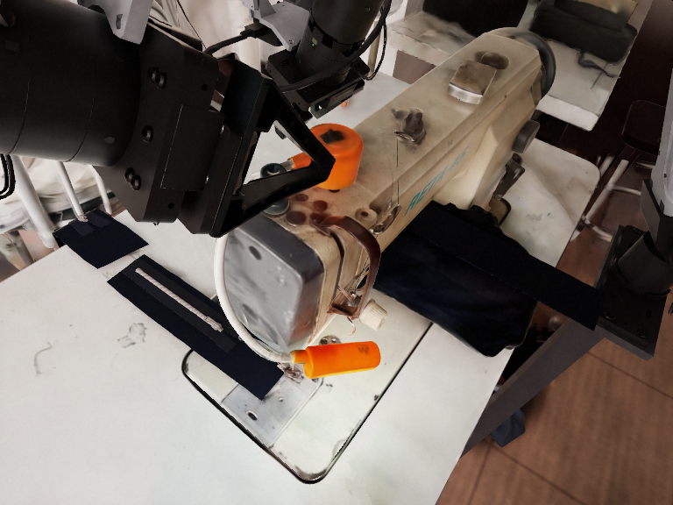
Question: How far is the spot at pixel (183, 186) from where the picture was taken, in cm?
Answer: 15.4

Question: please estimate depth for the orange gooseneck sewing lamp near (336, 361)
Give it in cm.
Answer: 32.1

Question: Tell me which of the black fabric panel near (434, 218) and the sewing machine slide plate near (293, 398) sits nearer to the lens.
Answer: sewing machine slide plate

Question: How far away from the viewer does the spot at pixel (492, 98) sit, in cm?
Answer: 40.1

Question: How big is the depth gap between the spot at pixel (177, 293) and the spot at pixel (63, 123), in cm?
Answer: 34.3

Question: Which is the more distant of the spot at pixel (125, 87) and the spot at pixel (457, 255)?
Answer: spot at pixel (457, 255)

